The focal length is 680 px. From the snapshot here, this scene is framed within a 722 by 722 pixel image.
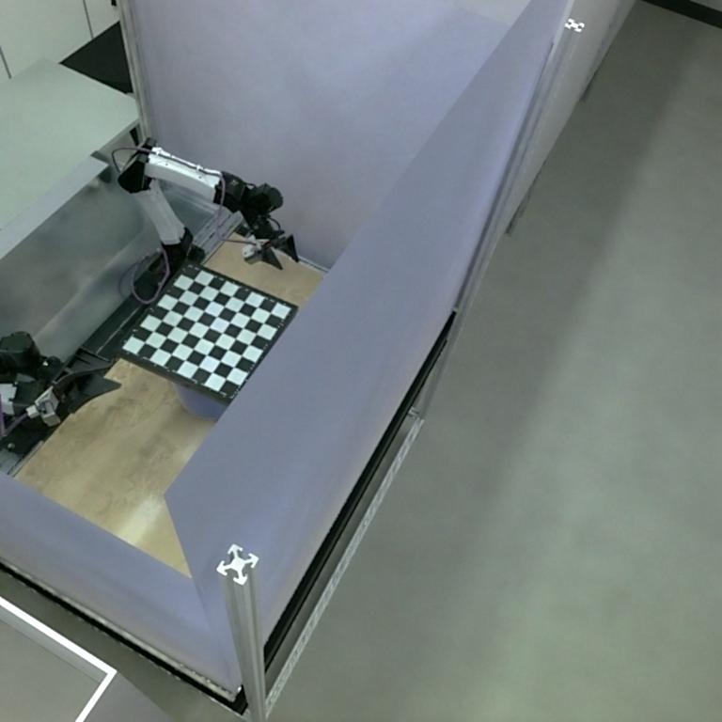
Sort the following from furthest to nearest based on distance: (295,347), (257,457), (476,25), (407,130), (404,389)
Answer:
1. (404,389)
2. (407,130)
3. (476,25)
4. (257,457)
5. (295,347)

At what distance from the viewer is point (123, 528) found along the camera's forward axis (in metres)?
1.631

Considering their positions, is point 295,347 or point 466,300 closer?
point 295,347

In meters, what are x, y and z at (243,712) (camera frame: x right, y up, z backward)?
(-0.263, -0.782, -1.513)

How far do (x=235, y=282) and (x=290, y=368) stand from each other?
109.3 centimetres

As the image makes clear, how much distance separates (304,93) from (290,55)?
0.318 feet

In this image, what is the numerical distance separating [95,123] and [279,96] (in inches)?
40.18

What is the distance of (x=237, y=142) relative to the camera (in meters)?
1.968

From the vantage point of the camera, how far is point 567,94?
2.201 metres

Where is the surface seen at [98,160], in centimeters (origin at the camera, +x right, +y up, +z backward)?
(-88.5, 67.6, -228.8)

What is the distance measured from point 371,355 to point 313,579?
2.704 ft

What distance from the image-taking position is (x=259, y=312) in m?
1.655

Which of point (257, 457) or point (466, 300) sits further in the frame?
point (466, 300)

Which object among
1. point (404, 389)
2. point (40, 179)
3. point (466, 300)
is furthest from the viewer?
point (40, 179)

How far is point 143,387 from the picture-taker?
1845 millimetres

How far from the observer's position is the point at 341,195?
1.927 metres

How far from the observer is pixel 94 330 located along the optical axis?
1.921m

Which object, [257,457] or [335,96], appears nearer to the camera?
[257,457]

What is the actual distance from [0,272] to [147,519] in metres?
0.909

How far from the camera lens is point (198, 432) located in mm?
1789

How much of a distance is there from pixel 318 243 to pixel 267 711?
1403mm

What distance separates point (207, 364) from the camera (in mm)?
1559

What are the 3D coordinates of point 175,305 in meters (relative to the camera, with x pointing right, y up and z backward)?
(-0.449, 0.135, -1.641)
